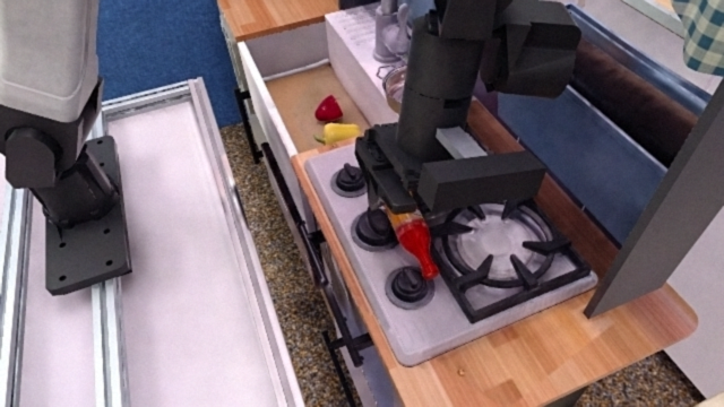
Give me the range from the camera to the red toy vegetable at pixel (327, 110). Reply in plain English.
It's 810 mm away.
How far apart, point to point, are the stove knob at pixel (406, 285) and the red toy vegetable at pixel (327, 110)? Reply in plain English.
The distance is about 418 mm.
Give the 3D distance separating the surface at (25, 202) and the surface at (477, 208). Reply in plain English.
I get 482 mm.
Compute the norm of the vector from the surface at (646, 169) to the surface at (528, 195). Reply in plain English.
About 103 mm.
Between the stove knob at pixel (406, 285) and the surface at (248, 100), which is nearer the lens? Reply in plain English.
Going with the stove knob at pixel (406, 285).
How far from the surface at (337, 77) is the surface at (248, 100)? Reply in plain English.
Best guess: 245 mm.
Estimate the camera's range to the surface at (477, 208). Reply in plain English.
527 mm or so.
